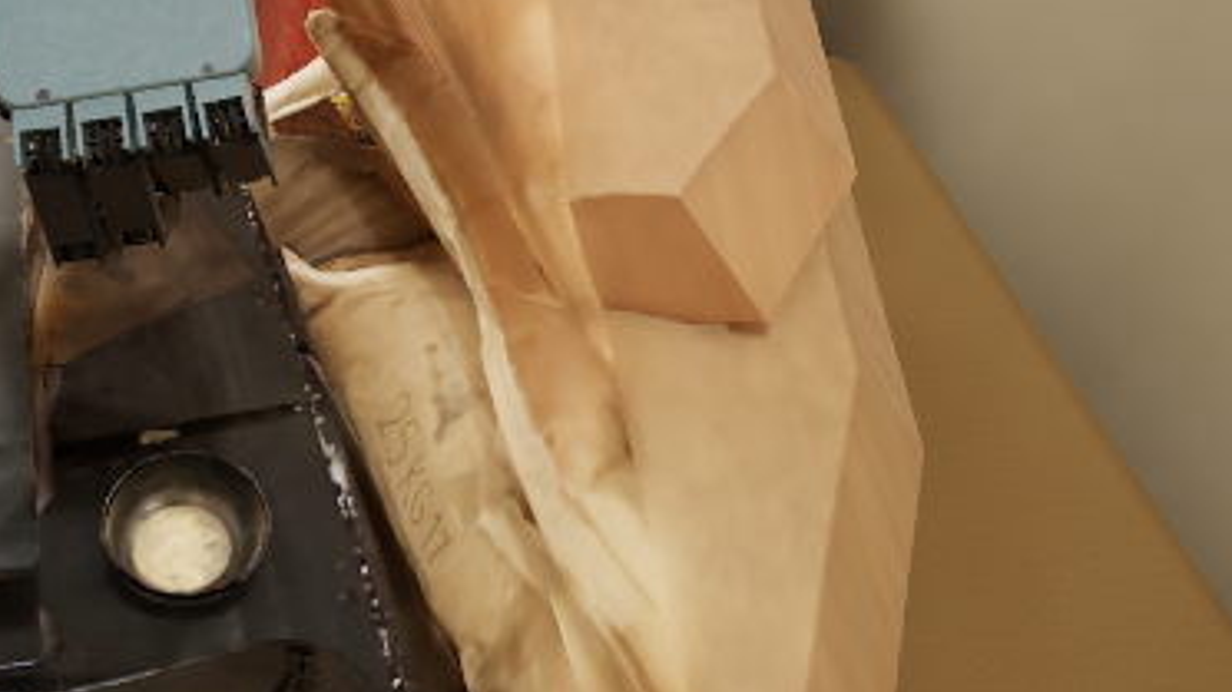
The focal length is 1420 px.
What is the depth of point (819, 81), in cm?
102.5
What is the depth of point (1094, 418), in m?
1.330
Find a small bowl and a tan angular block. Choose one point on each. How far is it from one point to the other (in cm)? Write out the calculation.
Small bowl: pixel (210, 534), depth ~ 91.0 cm
Tan angular block: pixel (577, 91), depth ~ 87.2 cm
Gap across the image ~ 36.6 cm
Depth gap = 91.0 - 87.2 = 3.8 cm
Total distance = sqrt(gap across the image**2 + depth gap**2) = sqrt(36.6**2 + 3.8**2) = 36.8 cm
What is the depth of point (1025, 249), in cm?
149.3
